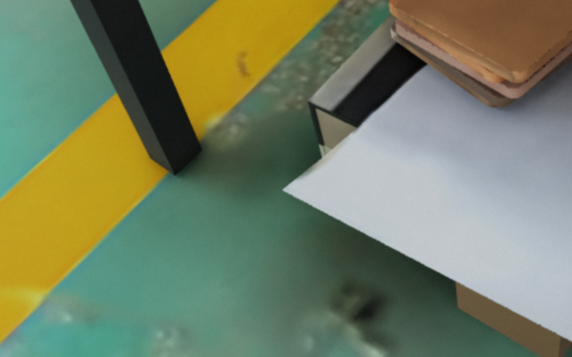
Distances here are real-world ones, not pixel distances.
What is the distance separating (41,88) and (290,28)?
32.0cm

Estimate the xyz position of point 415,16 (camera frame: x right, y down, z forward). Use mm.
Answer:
(82, -102, 514)

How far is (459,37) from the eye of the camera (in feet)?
1.626

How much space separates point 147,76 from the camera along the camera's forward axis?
2.516 ft

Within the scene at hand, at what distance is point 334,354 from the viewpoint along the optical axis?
718 mm

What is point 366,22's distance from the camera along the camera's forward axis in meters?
0.958

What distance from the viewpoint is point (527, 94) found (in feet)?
1.707

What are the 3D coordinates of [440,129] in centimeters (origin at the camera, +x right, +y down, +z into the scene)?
(9.7, -3.1, 51.8)

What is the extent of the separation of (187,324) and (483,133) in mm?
368

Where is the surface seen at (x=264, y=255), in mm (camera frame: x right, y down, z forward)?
(-22, 73, 791)

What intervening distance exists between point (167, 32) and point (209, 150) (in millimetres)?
214

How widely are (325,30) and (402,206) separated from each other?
51.2cm

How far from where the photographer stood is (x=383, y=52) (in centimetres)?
56.8

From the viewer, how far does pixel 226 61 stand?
964 millimetres

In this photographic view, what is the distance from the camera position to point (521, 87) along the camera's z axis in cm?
48.8

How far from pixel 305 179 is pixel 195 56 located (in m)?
0.503

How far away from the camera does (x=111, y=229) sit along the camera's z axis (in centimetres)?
84.5
